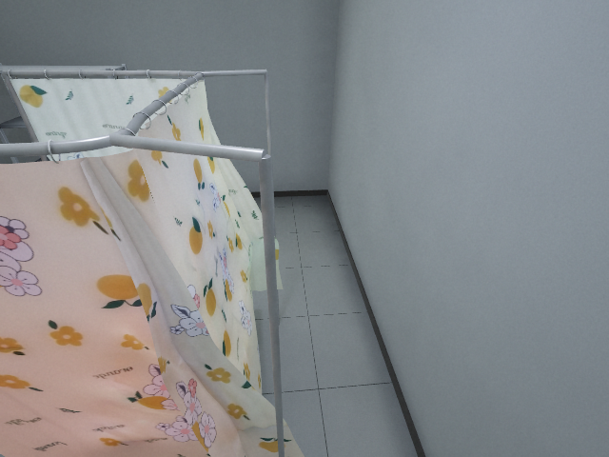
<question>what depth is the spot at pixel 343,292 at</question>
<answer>2.71 m</answer>
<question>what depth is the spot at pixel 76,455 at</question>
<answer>1.09 m</answer>
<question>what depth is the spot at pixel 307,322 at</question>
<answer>2.44 m</answer>
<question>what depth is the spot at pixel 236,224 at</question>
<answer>1.68 m</answer>
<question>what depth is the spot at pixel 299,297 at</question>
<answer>2.66 m</answer>
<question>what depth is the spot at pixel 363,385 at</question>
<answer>2.02 m</answer>
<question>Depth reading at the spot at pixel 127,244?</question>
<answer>0.65 m</answer>
